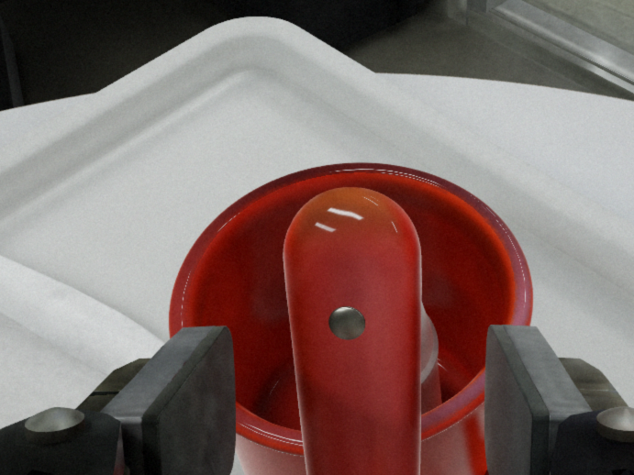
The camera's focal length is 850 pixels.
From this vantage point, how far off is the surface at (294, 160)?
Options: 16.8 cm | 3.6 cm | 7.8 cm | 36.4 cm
36.4 cm
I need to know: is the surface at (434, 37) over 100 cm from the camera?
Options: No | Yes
Yes
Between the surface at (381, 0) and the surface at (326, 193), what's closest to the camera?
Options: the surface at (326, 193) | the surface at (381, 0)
the surface at (326, 193)
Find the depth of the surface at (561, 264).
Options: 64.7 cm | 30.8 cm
30.8 cm
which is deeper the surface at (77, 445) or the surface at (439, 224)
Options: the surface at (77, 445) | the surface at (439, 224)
the surface at (439, 224)
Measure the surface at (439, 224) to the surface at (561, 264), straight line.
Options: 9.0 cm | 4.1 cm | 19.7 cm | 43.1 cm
9.0 cm
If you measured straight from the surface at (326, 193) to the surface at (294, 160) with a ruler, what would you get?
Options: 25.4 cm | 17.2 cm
25.4 cm
